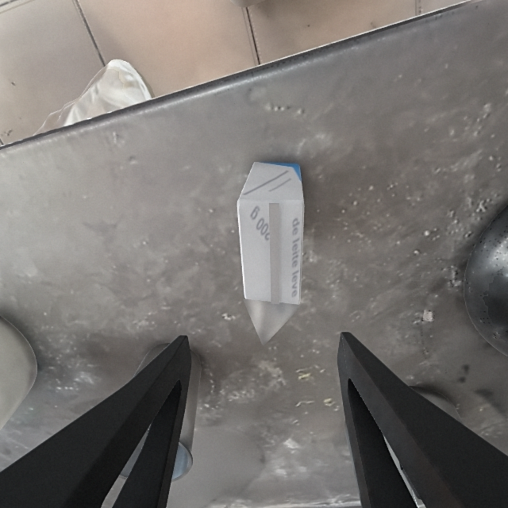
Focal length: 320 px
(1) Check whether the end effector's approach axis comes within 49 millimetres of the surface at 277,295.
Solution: yes
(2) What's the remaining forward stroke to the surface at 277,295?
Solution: 67 millimetres
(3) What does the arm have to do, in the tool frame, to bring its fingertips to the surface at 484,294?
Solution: right: 173 millimetres, then down: 68 millimetres, then forward: 127 millimetres
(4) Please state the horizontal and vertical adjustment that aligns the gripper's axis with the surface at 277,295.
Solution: right: 8 millimetres, then down: 29 millimetres
